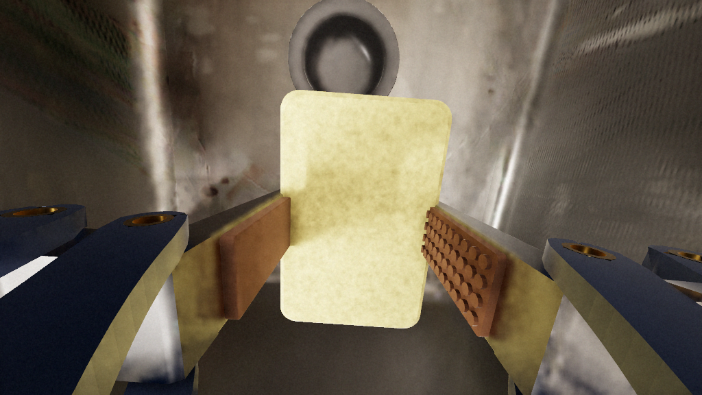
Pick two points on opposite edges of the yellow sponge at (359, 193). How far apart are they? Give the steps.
True size ≈ 9.3 cm
Edge pixels: (350, 324), (367, 94)
Size in pixels = √((367 − 350)² + (324 − 94)²) = 231 px
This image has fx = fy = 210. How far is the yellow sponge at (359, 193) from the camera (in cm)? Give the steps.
Depth = focal length × true size / size in pixels = 210 × 9.3 / 231 = 8.5 cm
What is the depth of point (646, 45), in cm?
13.2
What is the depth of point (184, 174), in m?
0.227
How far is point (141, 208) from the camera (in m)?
0.213
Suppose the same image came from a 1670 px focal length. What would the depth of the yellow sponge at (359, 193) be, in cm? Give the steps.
Depth = focal length × true size / size in pixels = 1670 × 9.3 / 231 = 67.2 cm
